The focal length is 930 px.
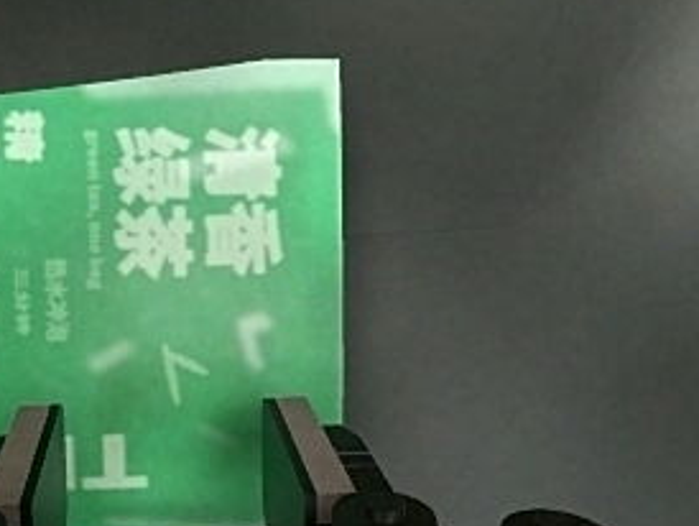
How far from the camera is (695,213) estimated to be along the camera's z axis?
184mm

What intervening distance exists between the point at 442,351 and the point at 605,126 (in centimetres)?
5.0

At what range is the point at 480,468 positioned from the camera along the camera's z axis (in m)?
0.191

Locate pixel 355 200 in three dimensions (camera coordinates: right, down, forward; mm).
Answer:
(1, -11, 173)

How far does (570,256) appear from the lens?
7.22 inches

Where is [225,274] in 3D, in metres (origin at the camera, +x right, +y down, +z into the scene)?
(-0.022, 0.002, 0.164)

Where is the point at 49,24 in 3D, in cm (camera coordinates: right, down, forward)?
(-5.0, -4.0, 15.0)

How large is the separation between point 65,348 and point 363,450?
0.055 metres

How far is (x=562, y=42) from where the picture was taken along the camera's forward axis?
0.171 metres

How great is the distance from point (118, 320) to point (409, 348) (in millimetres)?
56

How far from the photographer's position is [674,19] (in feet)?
0.572

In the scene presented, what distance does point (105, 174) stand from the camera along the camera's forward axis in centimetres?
15.7

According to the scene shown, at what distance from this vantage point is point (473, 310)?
0.601 feet

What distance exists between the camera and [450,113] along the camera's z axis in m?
0.171

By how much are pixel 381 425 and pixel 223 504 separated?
3.4cm

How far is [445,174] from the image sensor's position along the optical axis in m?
0.175
